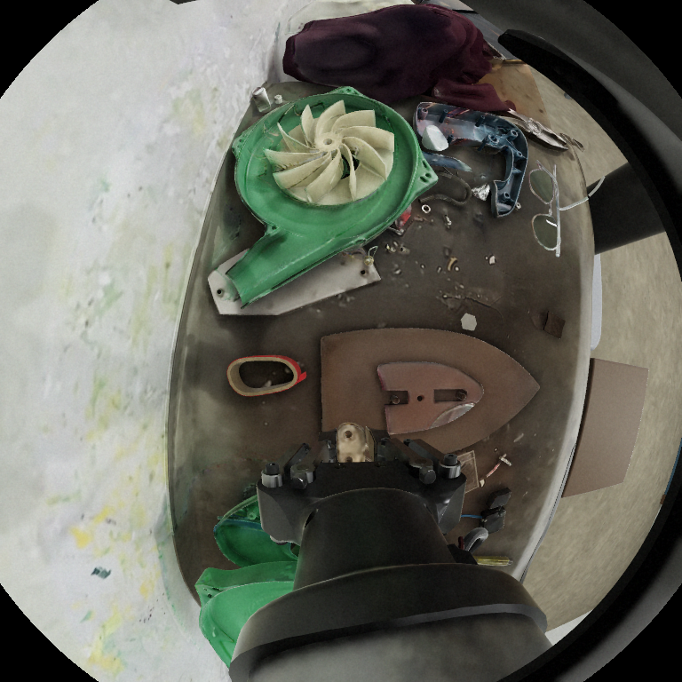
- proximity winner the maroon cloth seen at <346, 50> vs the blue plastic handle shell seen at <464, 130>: maroon cloth
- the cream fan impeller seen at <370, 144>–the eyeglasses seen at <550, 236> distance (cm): 25
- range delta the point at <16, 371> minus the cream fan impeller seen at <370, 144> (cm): -18
